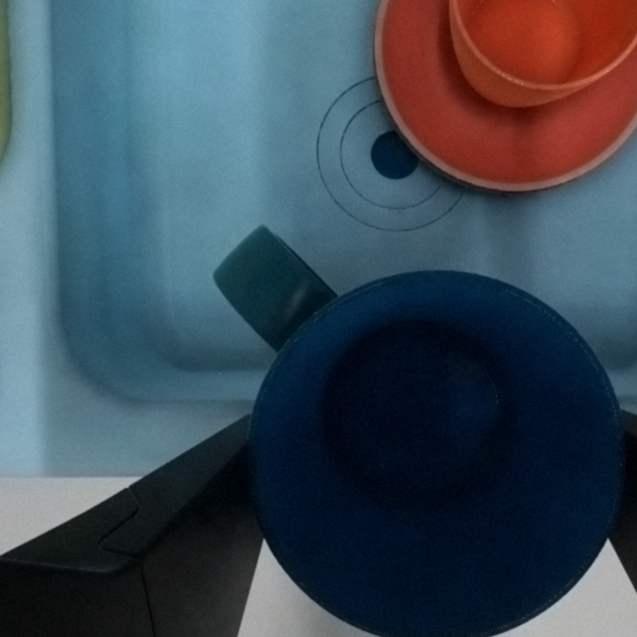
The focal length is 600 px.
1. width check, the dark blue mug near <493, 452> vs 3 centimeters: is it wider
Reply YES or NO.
YES
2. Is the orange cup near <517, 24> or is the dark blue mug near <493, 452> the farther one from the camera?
the orange cup
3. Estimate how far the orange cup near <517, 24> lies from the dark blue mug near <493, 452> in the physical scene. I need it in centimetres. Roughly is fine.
around 16 centimeters
